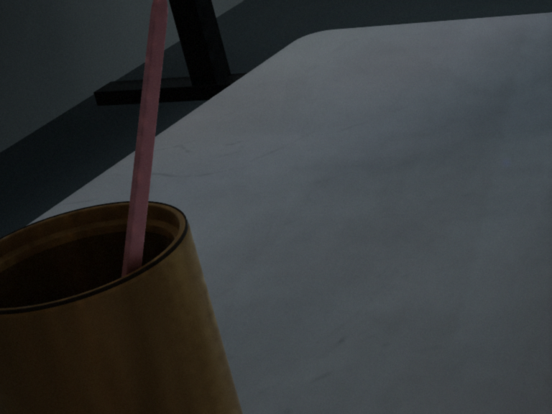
more distant: the pink stick seen at <143, 190> or the spot at pixel <238, 157>:
The spot at pixel <238, 157>.
the spot at pixel <187, 300> distance from lens:
21.2 inches.
the spot at pixel <294, 192> camera depth:
36.9 inches.
distance from camera to the spot at pixel <517, 249>:
31.1 inches.
the spot at pixel <525, 248> distance from lens:
31.1 inches.
estimated depth of the spot at pixel <405, 72>:
43.3 inches.
camera depth of the spot at pixel <389, 159>:
37.4 inches.
